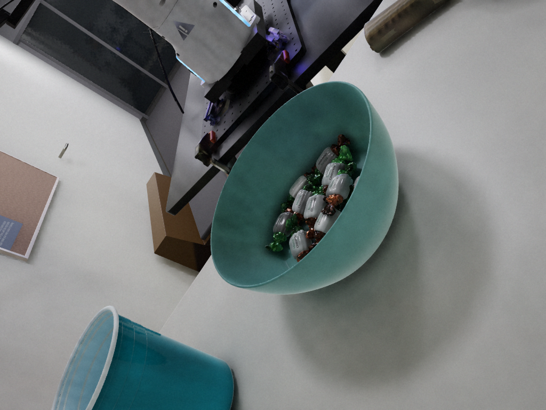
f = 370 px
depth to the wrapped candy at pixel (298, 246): 303 mm
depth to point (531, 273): 183 mm
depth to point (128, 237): 1872 mm
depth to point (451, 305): 206 mm
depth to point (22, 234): 1323 mm
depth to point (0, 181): 1575 mm
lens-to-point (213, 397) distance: 291 mm
